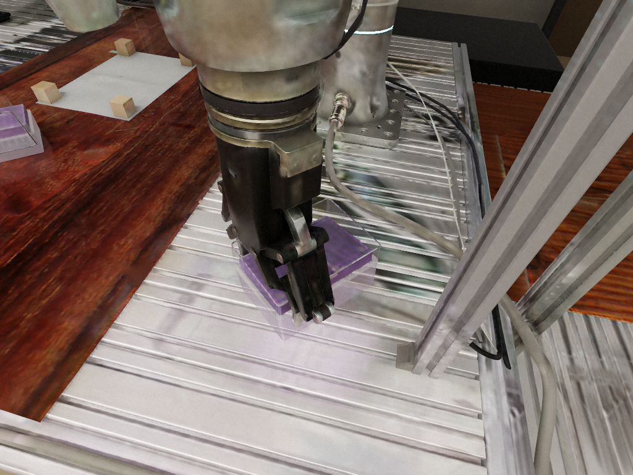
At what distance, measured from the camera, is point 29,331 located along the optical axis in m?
0.385

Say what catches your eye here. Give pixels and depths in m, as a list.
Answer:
- wooden block [126,108]: 0.673 m
- white paper [122,80]: 0.789 m

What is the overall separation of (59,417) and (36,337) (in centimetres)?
9.9

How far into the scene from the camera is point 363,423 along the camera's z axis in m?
0.340

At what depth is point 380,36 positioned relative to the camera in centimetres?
59.2

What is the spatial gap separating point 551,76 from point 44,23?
150.8cm

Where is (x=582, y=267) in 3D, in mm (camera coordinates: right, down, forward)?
(246, 28, 328)

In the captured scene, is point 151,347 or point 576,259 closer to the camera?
point 576,259

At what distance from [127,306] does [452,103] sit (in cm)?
74.7

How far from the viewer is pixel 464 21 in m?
1.385

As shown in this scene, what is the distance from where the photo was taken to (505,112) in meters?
0.983

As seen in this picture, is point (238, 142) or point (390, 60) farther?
point (390, 60)

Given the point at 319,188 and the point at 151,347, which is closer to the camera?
the point at 319,188

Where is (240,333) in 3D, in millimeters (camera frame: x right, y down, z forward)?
(-85, 107, 396)

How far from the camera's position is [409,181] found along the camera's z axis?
1.950 ft

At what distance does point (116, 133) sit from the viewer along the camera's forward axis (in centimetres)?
64.9

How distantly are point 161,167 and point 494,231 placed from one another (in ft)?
1.744

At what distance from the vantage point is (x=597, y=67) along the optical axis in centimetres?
14.5
